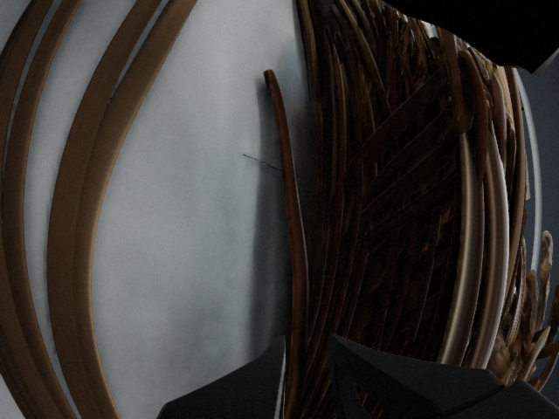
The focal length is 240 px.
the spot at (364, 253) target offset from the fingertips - Right 4cm, up 4cm, forward 3cm.
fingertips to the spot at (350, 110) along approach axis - 7cm.
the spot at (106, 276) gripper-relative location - Left 10cm, up 3cm, forward 1cm.
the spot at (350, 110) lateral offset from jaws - Right 4cm.
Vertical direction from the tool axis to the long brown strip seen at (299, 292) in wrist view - Up.
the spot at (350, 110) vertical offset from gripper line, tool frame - Up 13cm.
